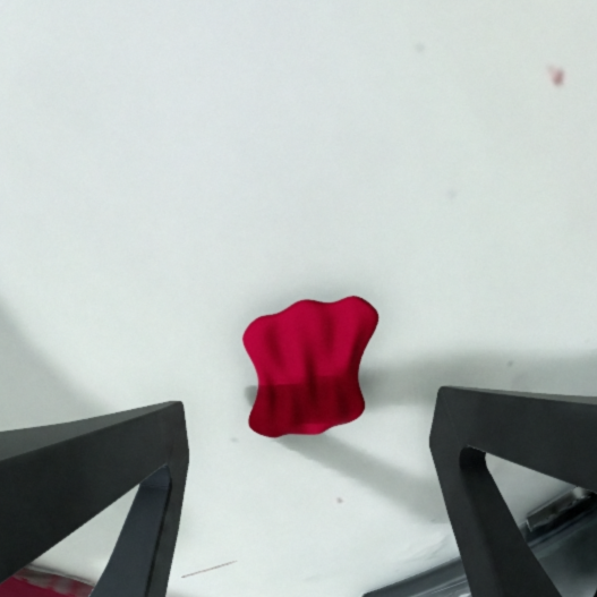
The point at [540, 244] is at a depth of 75 millimetres.
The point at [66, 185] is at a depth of 66 millimetres.
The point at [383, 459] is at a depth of 102 millimetres.
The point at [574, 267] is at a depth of 77 millimetres.
